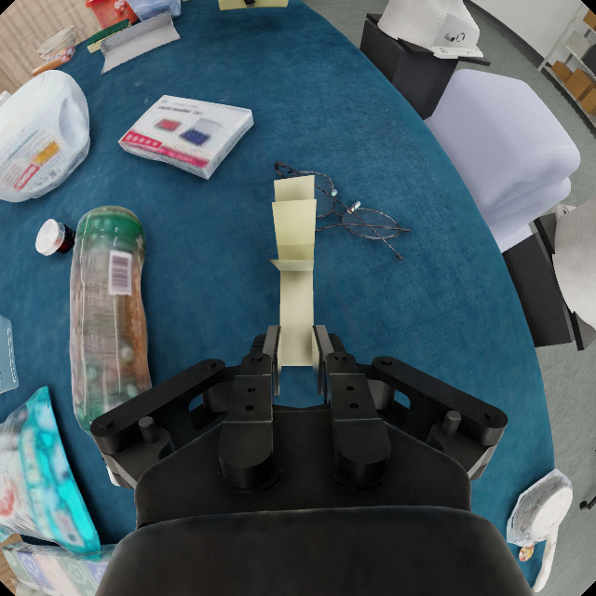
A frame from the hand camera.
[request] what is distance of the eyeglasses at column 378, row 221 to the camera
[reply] About 238 mm.
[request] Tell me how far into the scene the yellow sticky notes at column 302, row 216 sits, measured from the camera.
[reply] Close to 122 mm.
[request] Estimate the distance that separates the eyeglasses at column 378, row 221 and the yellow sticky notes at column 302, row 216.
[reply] Roughly 139 mm.
